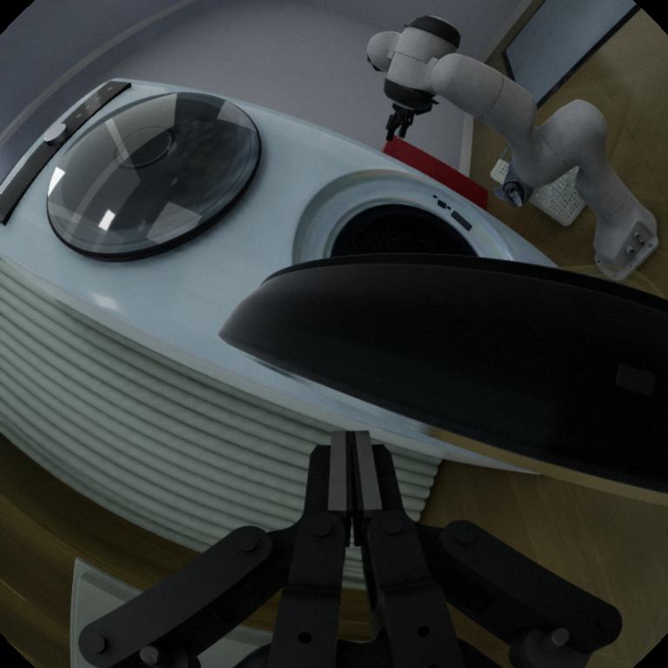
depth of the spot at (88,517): 541 millimetres
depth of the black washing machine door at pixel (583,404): 34 millimetres
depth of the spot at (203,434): 799 millimetres
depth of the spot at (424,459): 935 millimetres
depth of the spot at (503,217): 1182 millimetres
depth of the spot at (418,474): 931 millimetres
